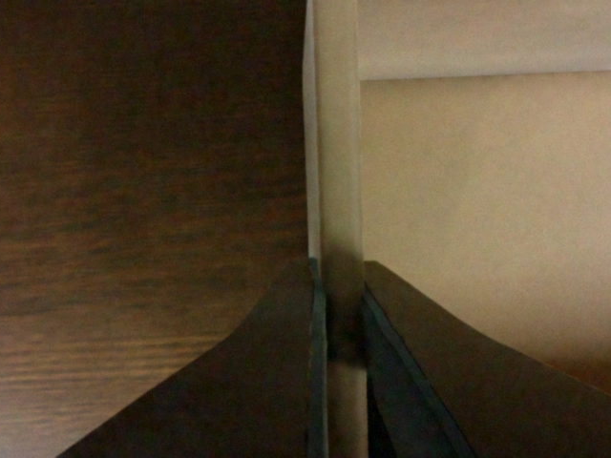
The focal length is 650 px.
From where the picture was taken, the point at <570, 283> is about 17.6cm away.
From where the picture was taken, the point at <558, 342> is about 17.7cm away.
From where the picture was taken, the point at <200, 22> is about 17.0cm away.
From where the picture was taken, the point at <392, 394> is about 5.7cm away.
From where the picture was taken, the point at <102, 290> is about 17.6cm away.
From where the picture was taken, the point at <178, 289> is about 17.7cm away.
